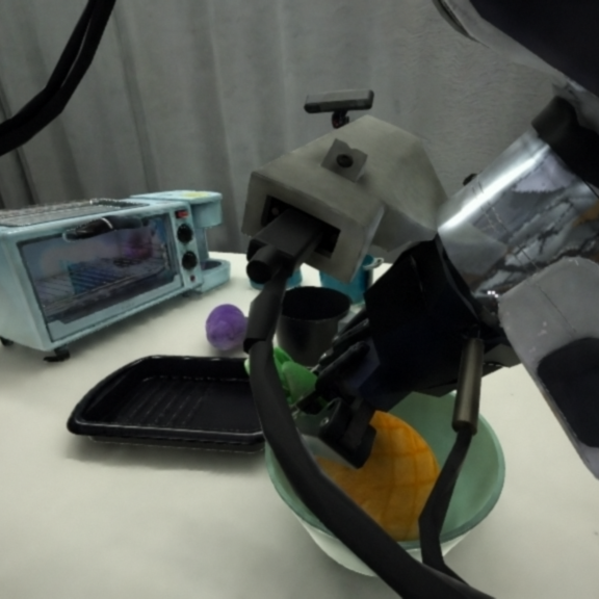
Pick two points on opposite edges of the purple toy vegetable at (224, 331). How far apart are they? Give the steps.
Real size: about 7.3 cm
Edges: (221, 349), (229, 303)
Apparent size = sqrt((229 - 221)^2 + (349 - 303)^2) = 47 px
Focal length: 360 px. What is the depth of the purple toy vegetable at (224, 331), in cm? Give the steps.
Depth = focal length * real size / apparent size = 360 * 7.3 / 47 = 55.9 cm
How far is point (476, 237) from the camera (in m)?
0.133
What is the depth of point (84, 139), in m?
1.345
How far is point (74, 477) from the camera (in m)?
0.354
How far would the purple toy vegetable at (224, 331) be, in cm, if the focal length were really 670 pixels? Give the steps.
Depth = focal length * real size / apparent size = 670 * 7.3 / 47 = 104.1 cm
